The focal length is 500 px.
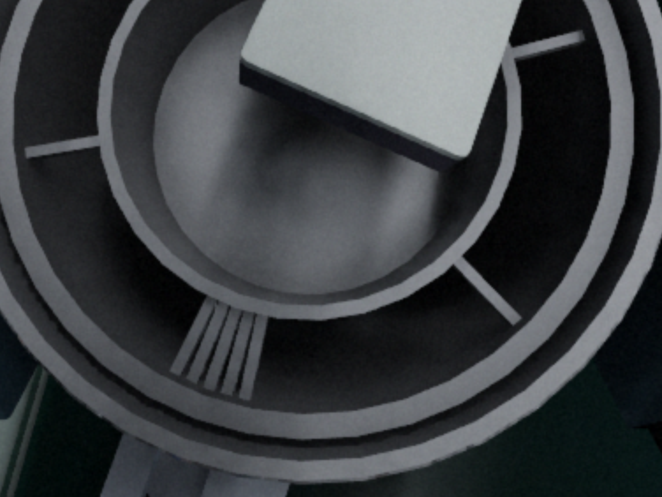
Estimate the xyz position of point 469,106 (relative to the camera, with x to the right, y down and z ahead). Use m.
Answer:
(0.010, -0.011, 0.038)

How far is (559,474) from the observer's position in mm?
124

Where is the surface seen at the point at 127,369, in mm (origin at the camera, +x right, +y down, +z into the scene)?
(-17, 10, 43)

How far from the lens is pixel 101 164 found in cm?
6.1

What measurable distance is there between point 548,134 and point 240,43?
0.036 metres

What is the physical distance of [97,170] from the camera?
60 millimetres

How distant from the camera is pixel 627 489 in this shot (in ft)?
0.408

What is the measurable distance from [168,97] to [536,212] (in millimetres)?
43

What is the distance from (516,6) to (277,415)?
0.038 m

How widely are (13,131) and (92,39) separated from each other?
1.6cm

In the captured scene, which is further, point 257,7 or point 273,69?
point 257,7

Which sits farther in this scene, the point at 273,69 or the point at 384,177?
the point at 384,177

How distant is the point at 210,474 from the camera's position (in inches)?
2.59

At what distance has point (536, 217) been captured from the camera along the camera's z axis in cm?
5.6

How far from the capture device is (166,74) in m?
0.055

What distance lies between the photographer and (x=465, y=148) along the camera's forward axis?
1.47 inches

